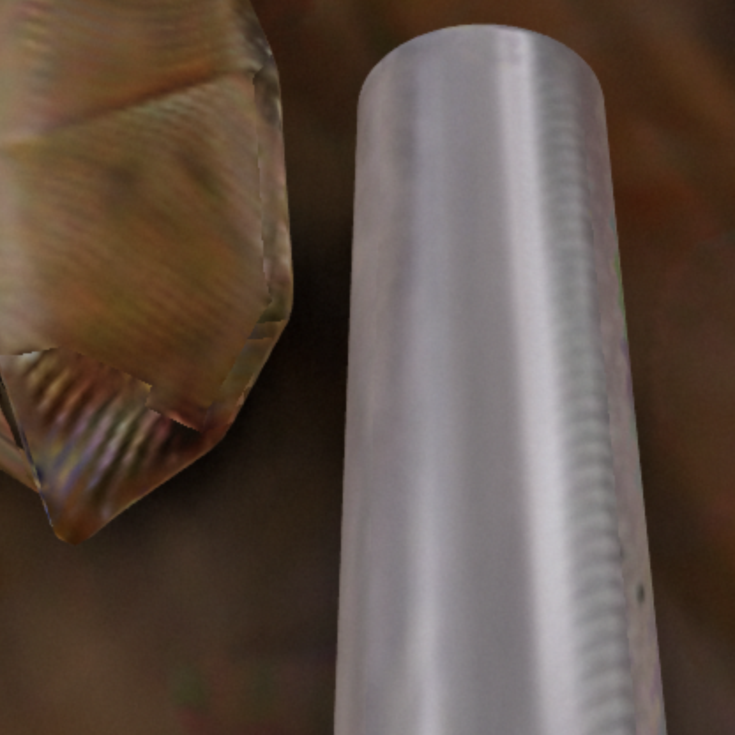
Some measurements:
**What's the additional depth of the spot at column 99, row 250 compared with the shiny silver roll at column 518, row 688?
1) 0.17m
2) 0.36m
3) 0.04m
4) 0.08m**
3

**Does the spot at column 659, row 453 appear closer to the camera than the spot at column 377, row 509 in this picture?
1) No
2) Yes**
1

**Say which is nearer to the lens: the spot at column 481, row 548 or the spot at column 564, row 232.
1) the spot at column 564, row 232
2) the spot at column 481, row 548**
2

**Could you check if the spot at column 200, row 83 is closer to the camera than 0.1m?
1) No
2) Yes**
1

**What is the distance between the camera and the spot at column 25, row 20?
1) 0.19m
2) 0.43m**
1

